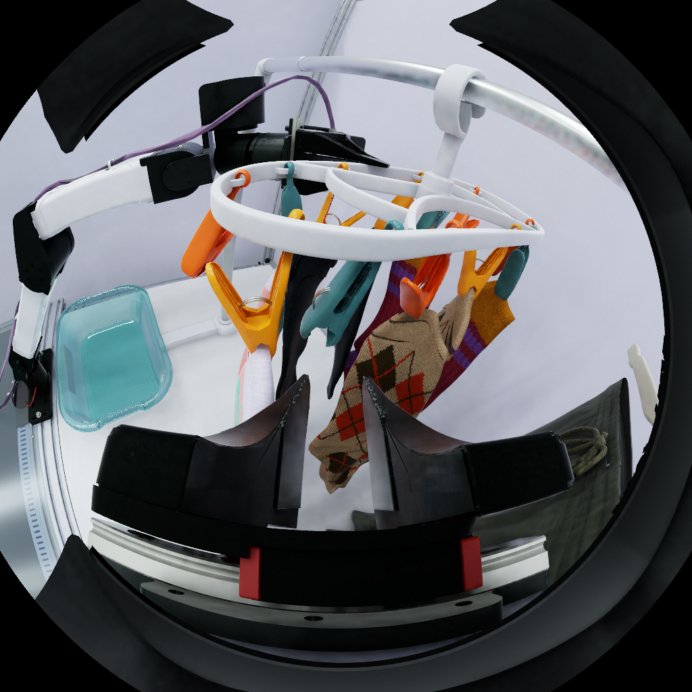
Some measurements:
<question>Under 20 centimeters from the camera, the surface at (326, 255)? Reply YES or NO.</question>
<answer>YES.</answer>
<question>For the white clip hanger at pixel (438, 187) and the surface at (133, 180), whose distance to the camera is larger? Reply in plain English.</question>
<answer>The surface at (133, 180), I'd say.</answer>
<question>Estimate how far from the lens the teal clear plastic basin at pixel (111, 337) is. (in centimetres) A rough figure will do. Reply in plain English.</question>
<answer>51 centimeters.</answer>
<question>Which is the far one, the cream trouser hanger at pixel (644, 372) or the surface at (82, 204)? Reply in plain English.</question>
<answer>The surface at (82, 204) is the farther one.</answer>
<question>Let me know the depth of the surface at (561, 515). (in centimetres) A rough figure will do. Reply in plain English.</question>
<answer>Its depth is about 11 centimeters.</answer>
